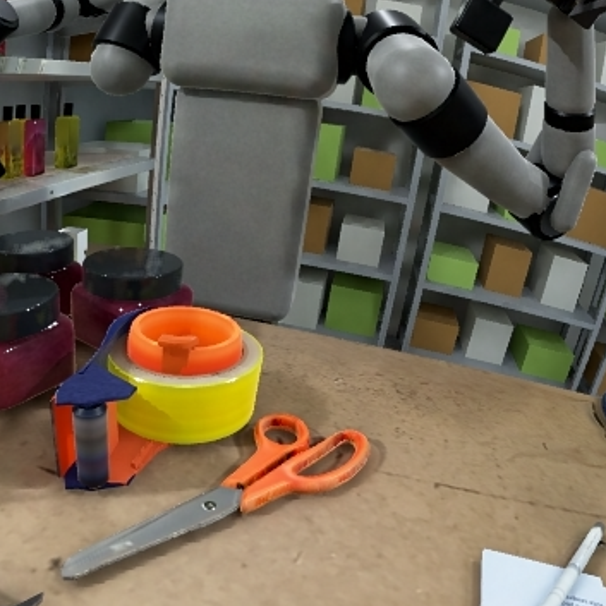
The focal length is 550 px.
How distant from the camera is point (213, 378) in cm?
32.3

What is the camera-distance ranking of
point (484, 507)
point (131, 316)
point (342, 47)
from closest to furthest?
1. point (484, 507)
2. point (131, 316)
3. point (342, 47)

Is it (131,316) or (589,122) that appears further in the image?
(589,122)

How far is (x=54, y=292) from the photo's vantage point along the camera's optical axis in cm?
35.7

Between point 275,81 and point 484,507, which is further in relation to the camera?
point 275,81

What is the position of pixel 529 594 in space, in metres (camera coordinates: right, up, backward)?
(0.121, -0.146, -0.239)

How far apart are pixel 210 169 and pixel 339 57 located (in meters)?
0.195

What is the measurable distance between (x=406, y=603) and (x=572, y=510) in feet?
0.522

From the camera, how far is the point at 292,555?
258 mm

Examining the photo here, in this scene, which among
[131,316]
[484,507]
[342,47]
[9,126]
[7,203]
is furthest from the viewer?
[9,126]

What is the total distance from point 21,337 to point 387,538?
26.2 centimetres

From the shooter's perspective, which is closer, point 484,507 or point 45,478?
point 45,478

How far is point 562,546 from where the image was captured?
0.944ft

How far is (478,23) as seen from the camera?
0.415m

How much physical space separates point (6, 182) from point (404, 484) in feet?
3.432

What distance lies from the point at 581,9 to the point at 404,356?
0.349 metres

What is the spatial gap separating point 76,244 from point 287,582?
1.281m

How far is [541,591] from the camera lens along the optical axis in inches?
9.51

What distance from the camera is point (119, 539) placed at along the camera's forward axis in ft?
0.780

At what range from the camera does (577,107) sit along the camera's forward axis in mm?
553

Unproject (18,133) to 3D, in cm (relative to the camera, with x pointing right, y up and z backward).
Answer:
(-59.6, 38.5, -103.2)

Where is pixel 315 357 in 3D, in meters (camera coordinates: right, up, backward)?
(0.011, -0.048, -0.478)

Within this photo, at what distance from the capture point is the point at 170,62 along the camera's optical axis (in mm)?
560
